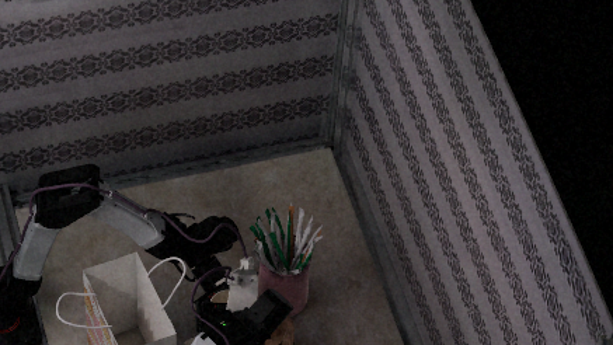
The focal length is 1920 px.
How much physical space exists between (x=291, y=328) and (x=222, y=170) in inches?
19.44

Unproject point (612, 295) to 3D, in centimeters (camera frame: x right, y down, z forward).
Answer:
(79.2, 31.8, 497.3)

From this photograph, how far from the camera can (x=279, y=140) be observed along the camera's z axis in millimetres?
4271

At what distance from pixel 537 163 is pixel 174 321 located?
3.669 feet

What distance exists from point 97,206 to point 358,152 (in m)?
0.78

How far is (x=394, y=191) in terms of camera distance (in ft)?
12.95

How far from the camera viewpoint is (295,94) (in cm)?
415.5

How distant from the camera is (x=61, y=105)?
3962 millimetres

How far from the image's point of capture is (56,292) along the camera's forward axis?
12.969ft

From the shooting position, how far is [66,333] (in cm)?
389.5

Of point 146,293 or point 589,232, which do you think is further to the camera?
point 589,232

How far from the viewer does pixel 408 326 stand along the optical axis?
397.7 cm

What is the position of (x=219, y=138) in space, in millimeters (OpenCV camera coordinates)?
(-190, -75, 4201)

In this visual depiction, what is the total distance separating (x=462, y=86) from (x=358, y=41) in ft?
2.10

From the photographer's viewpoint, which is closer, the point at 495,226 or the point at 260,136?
the point at 495,226

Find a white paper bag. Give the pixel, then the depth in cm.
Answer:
(135,306), 384.7 cm

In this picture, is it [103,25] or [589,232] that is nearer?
[103,25]

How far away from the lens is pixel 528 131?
3.09 meters
